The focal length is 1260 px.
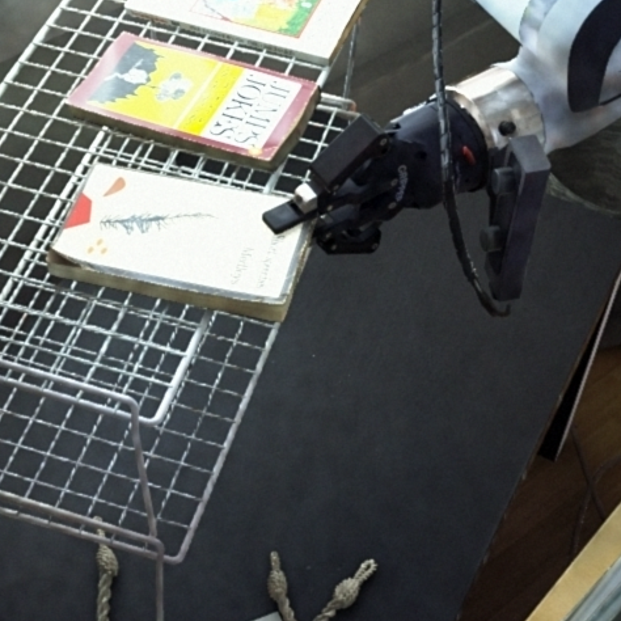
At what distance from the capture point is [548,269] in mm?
1439

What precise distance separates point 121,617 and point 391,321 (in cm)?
44.0

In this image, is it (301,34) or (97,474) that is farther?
(97,474)

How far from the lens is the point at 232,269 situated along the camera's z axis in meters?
0.896

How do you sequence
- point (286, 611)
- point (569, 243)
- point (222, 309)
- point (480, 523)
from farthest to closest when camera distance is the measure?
point (569, 243), point (480, 523), point (286, 611), point (222, 309)

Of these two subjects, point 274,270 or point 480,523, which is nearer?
point 274,270

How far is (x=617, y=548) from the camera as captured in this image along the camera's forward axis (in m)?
0.911

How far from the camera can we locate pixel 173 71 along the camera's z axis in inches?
40.98

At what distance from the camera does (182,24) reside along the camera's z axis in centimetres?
109.7

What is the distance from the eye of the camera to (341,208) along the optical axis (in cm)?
95.7

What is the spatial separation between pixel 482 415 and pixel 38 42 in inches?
22.91

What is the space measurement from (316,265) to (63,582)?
1.520ft

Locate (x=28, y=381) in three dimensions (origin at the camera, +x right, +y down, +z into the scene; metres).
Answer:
(-0.296, 0.075, 1.319)

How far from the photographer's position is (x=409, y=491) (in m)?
1.250

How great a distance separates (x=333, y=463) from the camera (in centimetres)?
126.9

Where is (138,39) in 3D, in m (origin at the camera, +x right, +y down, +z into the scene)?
(-0.146, -0.230, 1.068)

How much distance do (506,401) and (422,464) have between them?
4.79 inches
